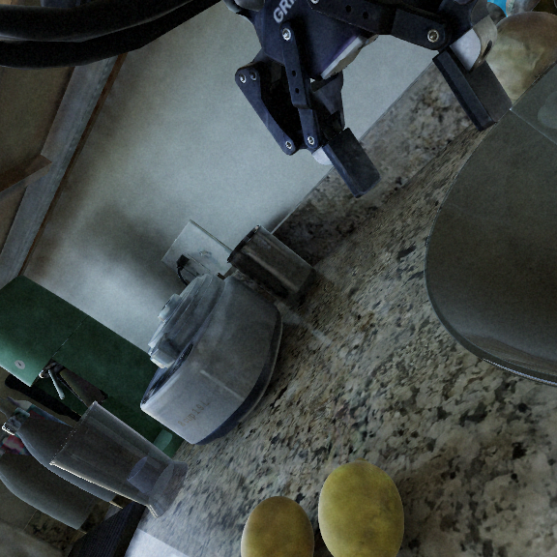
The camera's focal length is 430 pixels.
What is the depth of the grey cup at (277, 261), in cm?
74.4
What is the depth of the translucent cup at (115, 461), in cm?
64.5
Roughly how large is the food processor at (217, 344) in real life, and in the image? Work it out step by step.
Actual span ≈ 24.5 cm
Edge pixels: (163, 424), (254, 291)
Span in the image = √((254 − 163)² + (424 − 291)²) = 161 px
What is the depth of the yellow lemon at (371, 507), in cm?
26.8
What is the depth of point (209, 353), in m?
0.58
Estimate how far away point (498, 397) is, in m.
0.29
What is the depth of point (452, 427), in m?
0.31
